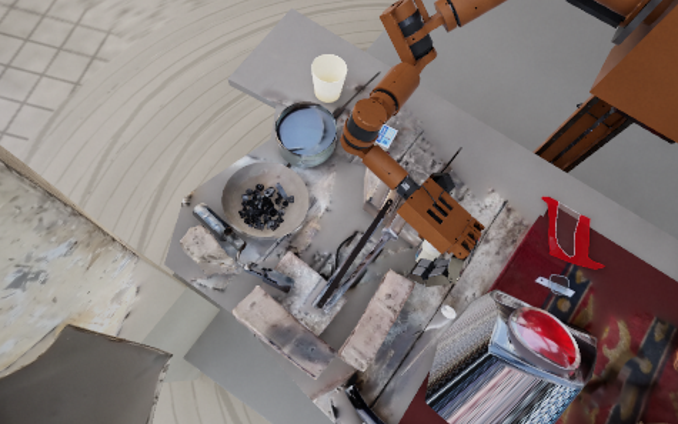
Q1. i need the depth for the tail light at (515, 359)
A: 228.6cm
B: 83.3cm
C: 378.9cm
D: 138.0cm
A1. B

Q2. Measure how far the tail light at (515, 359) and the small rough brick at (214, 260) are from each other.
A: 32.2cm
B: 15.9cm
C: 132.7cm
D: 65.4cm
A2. D

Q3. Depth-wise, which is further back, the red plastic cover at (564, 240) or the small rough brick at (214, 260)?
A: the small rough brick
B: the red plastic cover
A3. B

